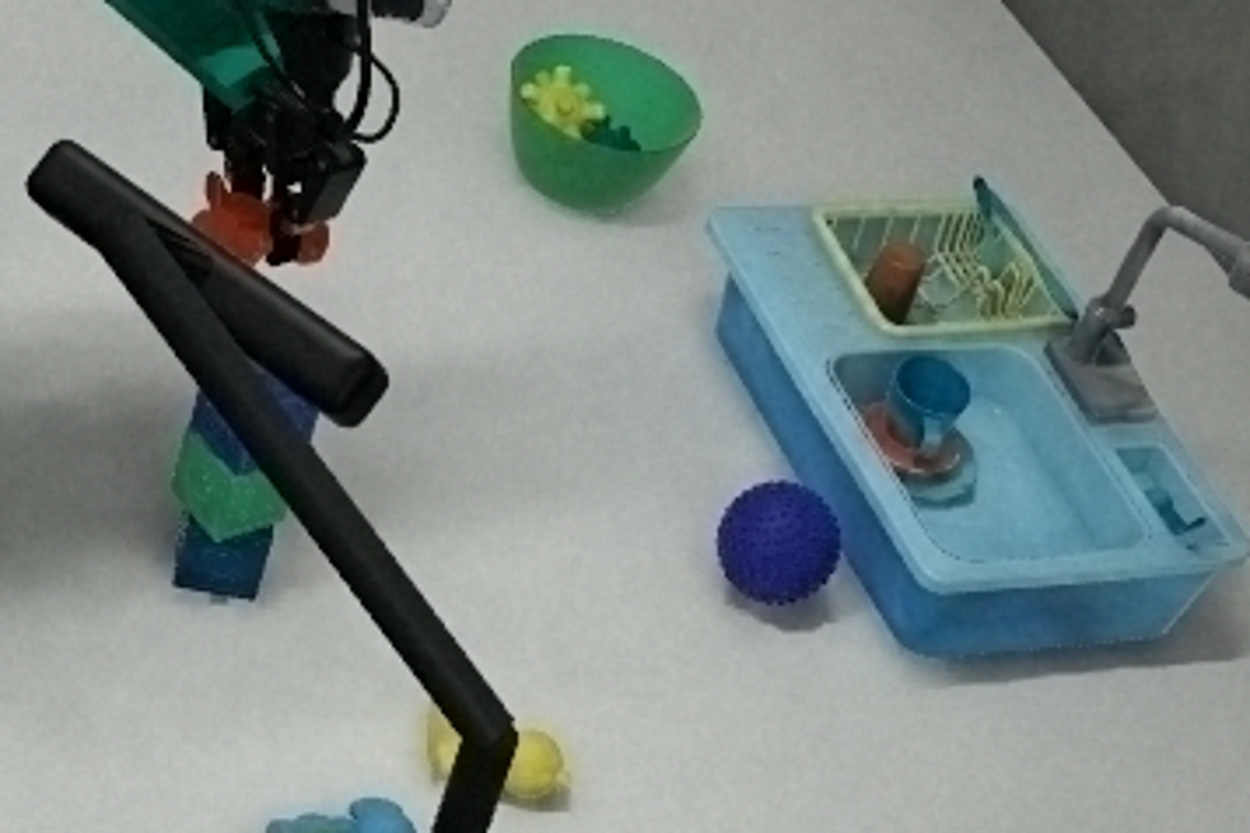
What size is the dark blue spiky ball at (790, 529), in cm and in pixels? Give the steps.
True size ≈ 8.2 cm
Edges: (735, 585), (822, 498)
Size in the image = sqrt((822 - 735)^2 + (585 - 498)^2) = 123 px
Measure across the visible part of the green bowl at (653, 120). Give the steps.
True size ≈ 14.6 cm
Edges: (511, 83), (673, 164)
Size in the image = sqrt((673 - 511)^2 + (164 - 83)^2) = 181 px
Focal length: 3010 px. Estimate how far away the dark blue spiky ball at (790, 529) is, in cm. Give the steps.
Depth = focal length * true size / size in the image = 3010 * 8.2 / 123 = 200.7 cm
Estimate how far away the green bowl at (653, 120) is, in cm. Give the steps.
Depth = focal length * true size / size in the image = 3010 * 14.6 / 181 = 242.8 cm
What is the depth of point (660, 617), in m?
2.016
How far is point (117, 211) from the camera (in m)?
1.203
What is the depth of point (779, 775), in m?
1.938
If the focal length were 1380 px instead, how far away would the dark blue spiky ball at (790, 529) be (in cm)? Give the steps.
Depth = focal length * true size / size in the image = 1380 * 8.2 / 123 = 92.0 cm
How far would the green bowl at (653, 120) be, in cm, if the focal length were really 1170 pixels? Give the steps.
Depth = focal length * true size / size in the image = 1170 * 14.6 / 181 = 94.4 cm
